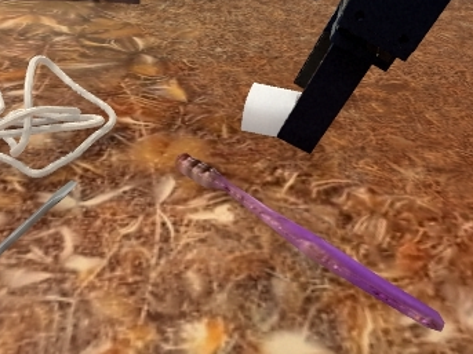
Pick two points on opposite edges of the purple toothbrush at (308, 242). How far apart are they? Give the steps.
True size ≈ 18.2 cm
Edges: (175, 157), (442, 329)
Size in pixels = sqrt((442 - 175)^2 + (329 - 157)^2) = 318 px
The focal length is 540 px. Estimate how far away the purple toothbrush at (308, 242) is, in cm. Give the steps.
Distance = focal length * true size / size in pixels = 540 * 18.2 / 318 = 30.9 cm
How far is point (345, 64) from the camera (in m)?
0.329
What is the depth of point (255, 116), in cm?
38.9
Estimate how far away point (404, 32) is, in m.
0.281
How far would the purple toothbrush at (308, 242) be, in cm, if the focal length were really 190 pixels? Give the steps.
Distance = focal length * true size / size in pixels = 190 * 18.2 / 318 = 10.9 cm
